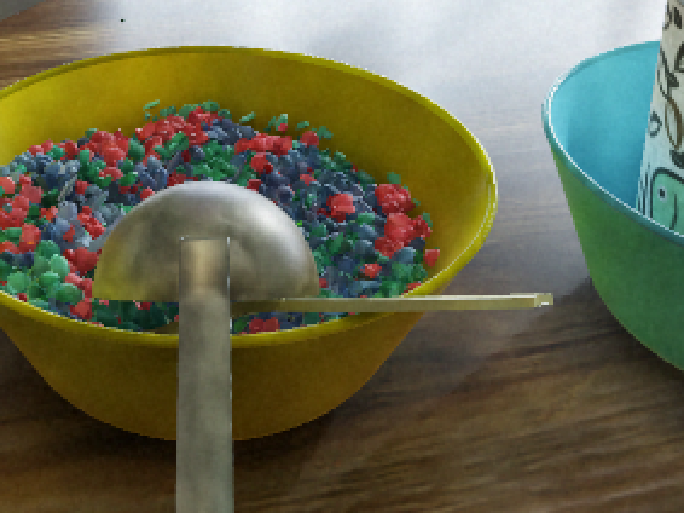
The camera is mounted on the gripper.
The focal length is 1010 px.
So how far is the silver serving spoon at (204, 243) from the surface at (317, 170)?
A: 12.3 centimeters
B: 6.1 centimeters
A: 12.3 centimeters
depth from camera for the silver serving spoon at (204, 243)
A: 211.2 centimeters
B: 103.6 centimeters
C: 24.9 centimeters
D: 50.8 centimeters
C: 24.9 centimeters
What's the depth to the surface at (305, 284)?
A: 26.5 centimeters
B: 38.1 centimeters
A: 26.5 centimeters
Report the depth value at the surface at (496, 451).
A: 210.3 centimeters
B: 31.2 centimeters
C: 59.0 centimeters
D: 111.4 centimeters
B: 31.2 centimeters
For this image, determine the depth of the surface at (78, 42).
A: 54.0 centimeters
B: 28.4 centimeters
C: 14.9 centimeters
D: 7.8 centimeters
A: 54.0 centimeters
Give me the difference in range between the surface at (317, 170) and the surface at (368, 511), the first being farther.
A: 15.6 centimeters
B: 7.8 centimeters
B: 7.8 centimeters
